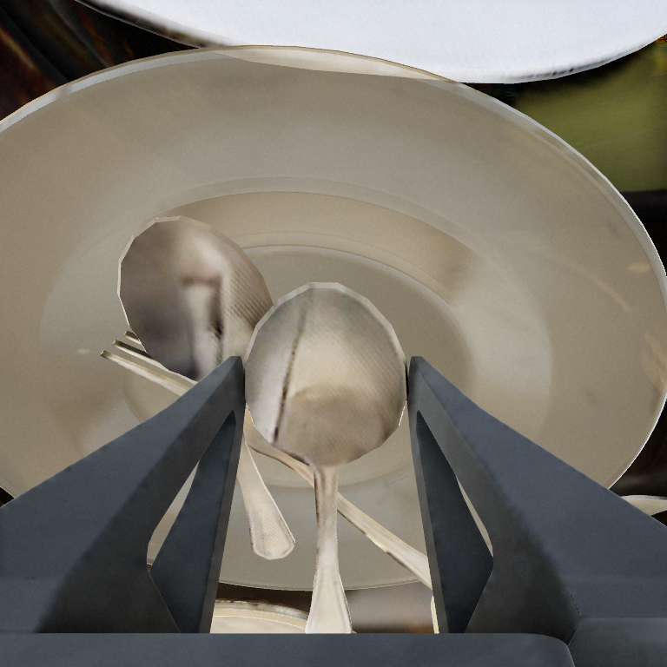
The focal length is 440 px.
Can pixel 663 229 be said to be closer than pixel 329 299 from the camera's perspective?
No

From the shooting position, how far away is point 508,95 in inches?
6.97

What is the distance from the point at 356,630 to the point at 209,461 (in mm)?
276

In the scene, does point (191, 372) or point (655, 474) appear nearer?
point (191, 372)

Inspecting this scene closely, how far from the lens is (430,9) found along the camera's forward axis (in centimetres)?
9.3

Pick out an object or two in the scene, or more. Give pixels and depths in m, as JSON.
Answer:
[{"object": "table spoon", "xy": [348, 395], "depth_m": 0.124}, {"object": "steel fork", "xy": [406, 551], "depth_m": 0.173}]

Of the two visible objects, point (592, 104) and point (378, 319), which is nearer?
point (378, 319)

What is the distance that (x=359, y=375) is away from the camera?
118mm

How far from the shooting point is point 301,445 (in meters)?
0.13

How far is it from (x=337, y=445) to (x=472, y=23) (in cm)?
11.1

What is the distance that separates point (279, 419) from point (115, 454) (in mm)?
60

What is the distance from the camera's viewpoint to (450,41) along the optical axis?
9.5 centimetres

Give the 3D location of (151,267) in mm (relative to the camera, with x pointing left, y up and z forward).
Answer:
(45, 16, 109)

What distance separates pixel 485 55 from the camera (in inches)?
3.87

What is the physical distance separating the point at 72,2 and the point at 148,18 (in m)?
0.04

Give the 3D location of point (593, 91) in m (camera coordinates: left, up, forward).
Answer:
(-0.102, 0.095, 0.173)

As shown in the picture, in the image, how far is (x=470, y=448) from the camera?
72 millimetres

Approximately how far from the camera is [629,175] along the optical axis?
0.12 m
